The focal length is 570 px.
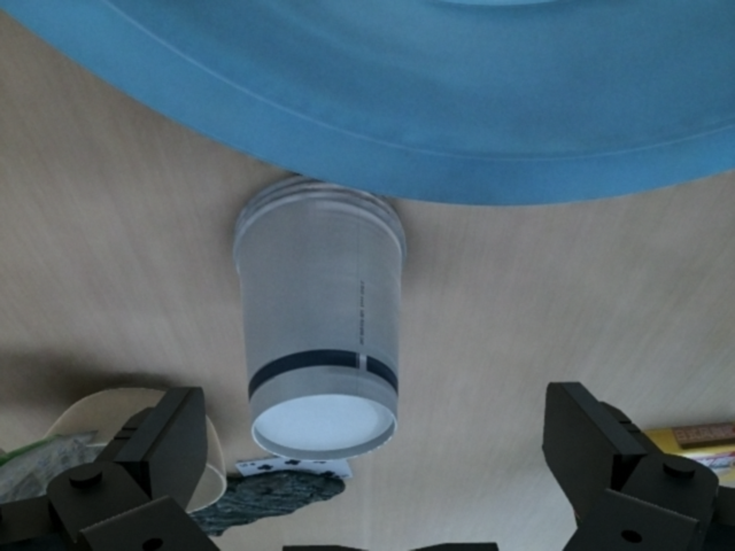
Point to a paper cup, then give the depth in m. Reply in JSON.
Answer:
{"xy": [325, 366], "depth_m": 0.194}

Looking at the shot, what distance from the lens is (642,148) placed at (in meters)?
0.126

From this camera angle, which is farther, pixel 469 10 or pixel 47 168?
pixel 47 168

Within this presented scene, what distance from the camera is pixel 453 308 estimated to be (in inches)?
12.69

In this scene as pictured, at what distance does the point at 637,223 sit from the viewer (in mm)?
281

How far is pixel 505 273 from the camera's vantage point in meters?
0.303

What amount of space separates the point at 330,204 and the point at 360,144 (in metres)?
0.118

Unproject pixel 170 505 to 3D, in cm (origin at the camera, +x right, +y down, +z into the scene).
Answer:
(-2.8, 3.3, 8.0)

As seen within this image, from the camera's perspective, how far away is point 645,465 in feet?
0.325

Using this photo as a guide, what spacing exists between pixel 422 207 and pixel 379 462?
0.282 m

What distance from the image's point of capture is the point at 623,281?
0.315m

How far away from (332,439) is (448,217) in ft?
0.376

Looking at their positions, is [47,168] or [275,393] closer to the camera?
[275,393]

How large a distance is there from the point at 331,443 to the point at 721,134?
0.168m

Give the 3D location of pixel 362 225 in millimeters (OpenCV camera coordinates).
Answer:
(-2, -21, 236)

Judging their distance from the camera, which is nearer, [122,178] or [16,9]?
[16,9]

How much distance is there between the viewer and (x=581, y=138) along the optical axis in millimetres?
126

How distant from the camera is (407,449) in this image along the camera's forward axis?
18.08 inches
